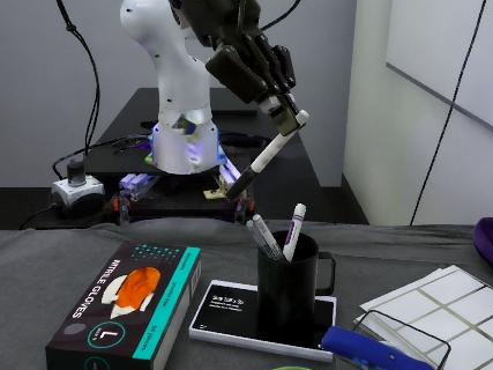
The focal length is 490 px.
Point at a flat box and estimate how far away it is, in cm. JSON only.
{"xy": [232, 326], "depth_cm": 67.0}
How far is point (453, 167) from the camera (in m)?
1.39
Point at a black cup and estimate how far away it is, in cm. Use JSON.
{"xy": [279, 297], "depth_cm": 64.9}
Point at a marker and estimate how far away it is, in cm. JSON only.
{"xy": [258, 221], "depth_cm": 59.5}
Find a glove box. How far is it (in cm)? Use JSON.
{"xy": [121, 343], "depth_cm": 58.2}
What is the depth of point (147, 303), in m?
0.64
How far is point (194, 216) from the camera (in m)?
1.00
